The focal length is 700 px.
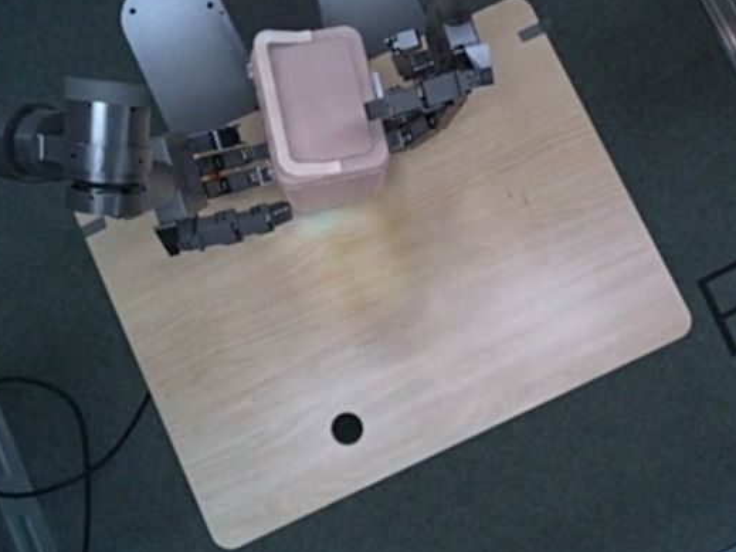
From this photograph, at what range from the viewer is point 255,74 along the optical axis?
3.101 ft

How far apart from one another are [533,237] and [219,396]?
1.767ft

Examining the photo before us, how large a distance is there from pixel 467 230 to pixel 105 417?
1023 millimetres

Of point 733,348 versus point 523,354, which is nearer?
point 523,354

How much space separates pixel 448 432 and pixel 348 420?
0.601 m

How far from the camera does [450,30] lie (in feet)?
2.532

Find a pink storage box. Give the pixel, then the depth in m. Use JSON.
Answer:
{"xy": [336, 148], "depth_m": 0.922}

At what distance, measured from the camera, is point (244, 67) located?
1268mm

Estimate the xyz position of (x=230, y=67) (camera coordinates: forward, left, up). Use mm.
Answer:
(1282, 252, 382)

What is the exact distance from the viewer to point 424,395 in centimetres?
105.6

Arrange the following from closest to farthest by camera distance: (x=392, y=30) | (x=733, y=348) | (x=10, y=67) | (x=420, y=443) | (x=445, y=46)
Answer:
(x=445, y=46) → (x=420, y=443) → (x=392, y=30) → (x=733, y=348) → (x=10, y=67)

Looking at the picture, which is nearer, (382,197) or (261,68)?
(261,68)

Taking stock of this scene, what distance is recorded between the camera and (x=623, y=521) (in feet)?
5.173

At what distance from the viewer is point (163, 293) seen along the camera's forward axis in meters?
1.083

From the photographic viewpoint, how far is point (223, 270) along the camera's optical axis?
3.554 feet

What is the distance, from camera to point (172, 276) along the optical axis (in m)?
1.085

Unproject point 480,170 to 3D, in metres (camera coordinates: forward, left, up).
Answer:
(1.085, -0.175, 0.164)

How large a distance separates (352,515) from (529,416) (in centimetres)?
46.4
